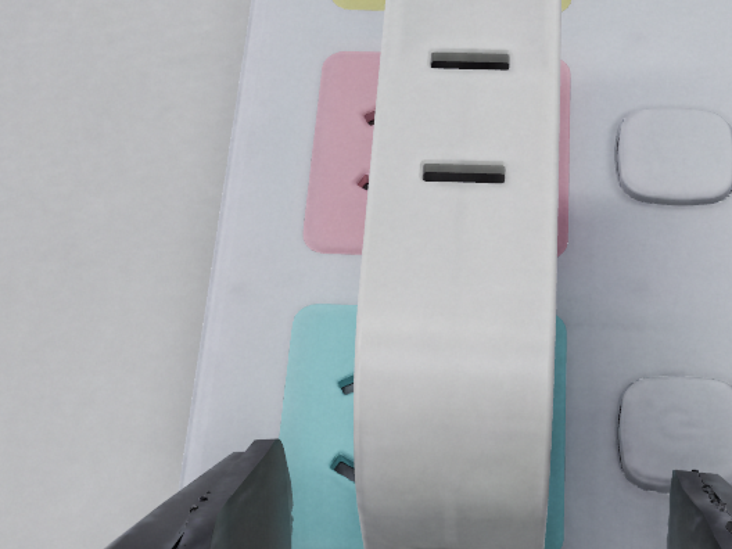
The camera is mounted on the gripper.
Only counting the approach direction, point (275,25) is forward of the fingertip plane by 3.4 in.
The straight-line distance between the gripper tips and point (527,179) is 1.1 in.
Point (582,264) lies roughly 2.2 in from the fingertips.
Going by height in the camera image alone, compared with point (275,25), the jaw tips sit lower.
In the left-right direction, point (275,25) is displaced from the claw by 1.2 in left.
